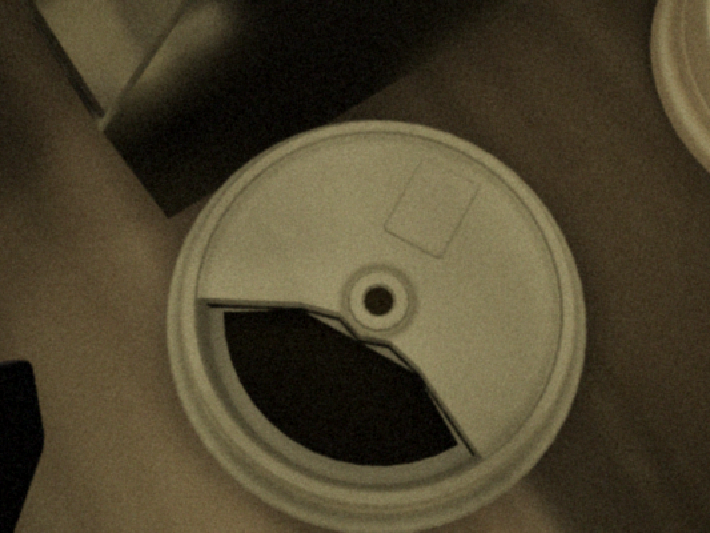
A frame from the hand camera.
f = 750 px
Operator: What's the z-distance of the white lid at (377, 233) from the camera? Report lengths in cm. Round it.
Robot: 16 centimetres
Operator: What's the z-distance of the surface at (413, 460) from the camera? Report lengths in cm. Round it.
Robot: 15 centimetres
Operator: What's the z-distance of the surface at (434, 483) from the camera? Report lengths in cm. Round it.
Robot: 15 centimetres
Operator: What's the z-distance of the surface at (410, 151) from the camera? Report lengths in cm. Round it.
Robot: 16 centimetres
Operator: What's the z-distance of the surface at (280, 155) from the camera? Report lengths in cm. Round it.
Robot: 16 centimetres
